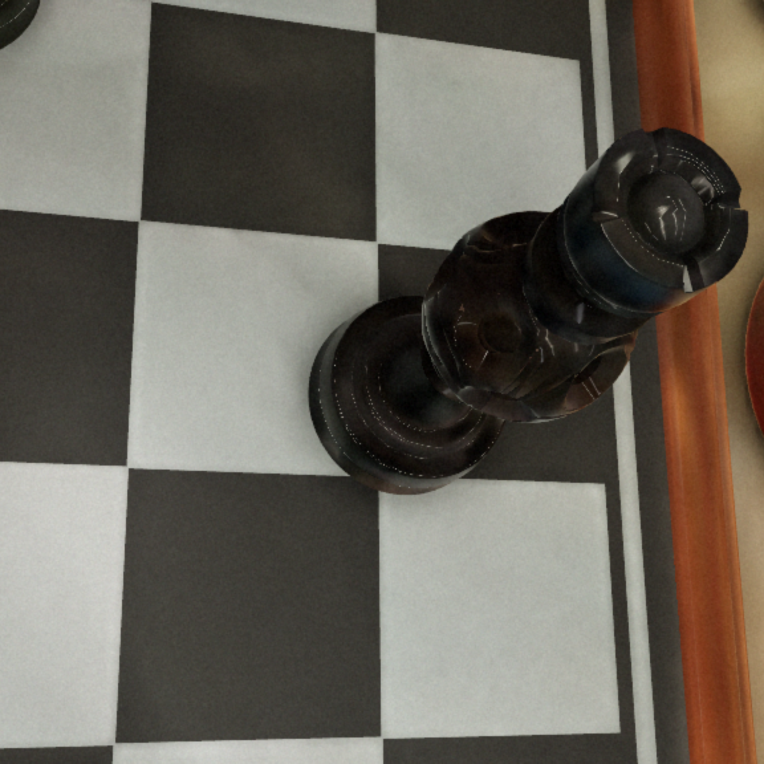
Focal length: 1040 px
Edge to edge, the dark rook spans 25 mm.
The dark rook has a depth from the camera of 120 mm.
